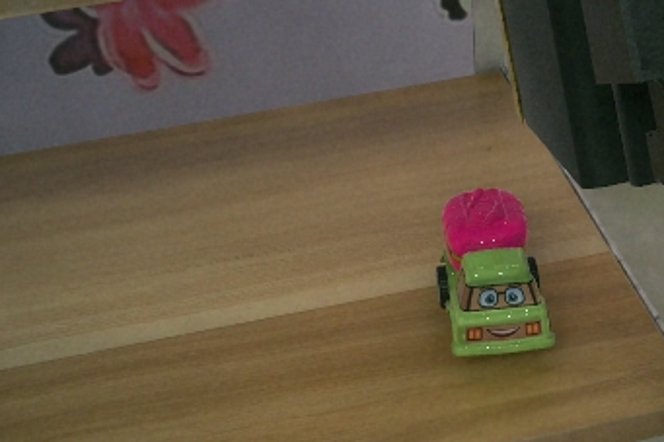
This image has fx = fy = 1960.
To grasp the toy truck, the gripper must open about 0.032 meters.
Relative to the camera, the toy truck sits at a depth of 0.579 meters.
